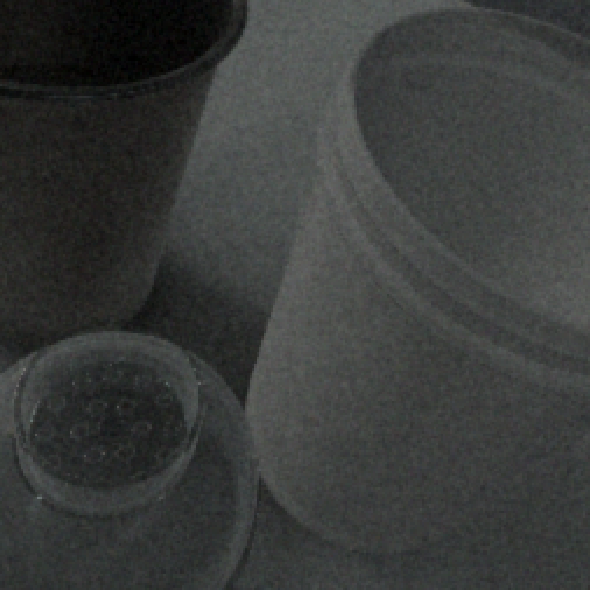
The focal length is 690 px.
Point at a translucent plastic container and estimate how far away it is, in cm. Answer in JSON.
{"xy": [546, 159], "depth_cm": 20.4}
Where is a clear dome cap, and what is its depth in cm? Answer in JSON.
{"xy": [208, 490], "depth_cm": 16.6}
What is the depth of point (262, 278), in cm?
27.6
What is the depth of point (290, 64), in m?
0.371
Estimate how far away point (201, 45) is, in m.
0.198
